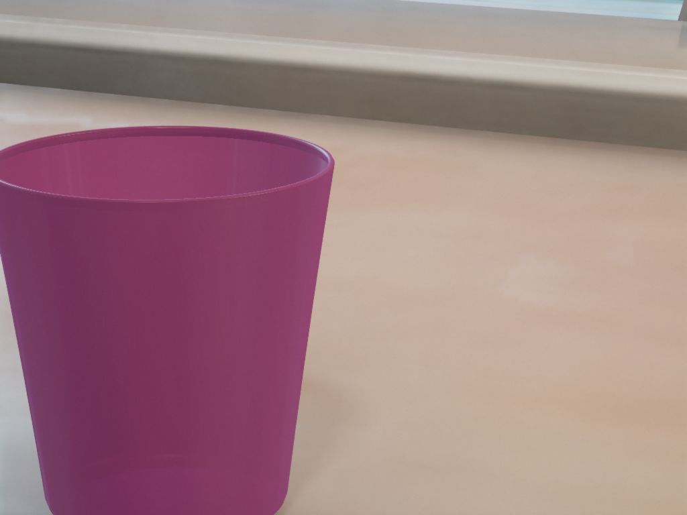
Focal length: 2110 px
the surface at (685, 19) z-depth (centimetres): 89.0
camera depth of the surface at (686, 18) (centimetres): 89.0
